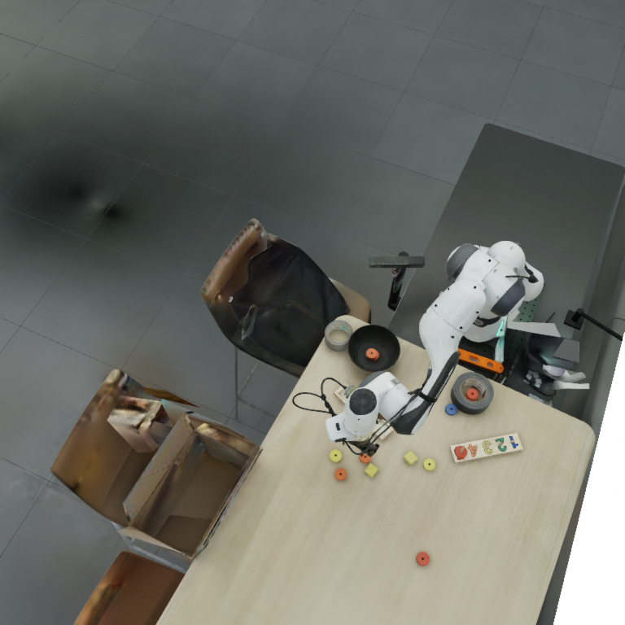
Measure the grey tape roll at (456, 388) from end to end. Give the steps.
Actual span ~ 13.6 cm
Edge pixels: (462, 412), (481, 374)
Span in the image = sqrt((481 - 462)**2 + (412 - 374)**2) = 42 px
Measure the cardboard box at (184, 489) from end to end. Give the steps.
Actual span ~ 38.6 cm
Edge pixels: (153, 545), (219, 429)
Span in the image = sqrt((219 - 153)**2 + (545 - 429)**2) = 133 px
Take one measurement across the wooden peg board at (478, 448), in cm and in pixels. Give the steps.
Actual span ~ 21.8 cm
Edge pixels: (451, 454), (519, 441)
Span in the image = sqrt((519 - 451)**2 + (454 - 441)**2) = 69 px
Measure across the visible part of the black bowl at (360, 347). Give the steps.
Actual span ~ 17.0 cm
Edge pixels: (347, 349), (400, 349)
Span in the image = 400 - 347 = 53 px
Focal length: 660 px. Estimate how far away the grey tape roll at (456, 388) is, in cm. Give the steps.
Depth = focal length * actual span / span in the image = 660 * 13.6 / 42 = 213.7 cm
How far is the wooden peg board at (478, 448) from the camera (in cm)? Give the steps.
Depth = focal length * actual span / span in the image = 660 * 21.8 / 69 = 208.5 cm
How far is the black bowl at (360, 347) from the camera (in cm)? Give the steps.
Depth = focal length * actual span / span in the image = 660 * 17.0 / 53 = 211.7 cm
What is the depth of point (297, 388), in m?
2.125
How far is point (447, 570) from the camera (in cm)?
185.3
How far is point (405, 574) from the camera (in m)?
1.847
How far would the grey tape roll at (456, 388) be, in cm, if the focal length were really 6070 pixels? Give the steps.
Depth = focal length * actual span / span in the image = 6070 * 13.6 / 42 = 1965.5 cm
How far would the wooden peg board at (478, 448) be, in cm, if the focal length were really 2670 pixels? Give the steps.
Depth = focal length * actual span / span in the image = 2670 * 21.8 / 69 = 843.6 cm
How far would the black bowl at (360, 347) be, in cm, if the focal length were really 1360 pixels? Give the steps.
Depth = focal length * actual span / span in the image = 1360 * 17.0 / 53 = 436.2 cm
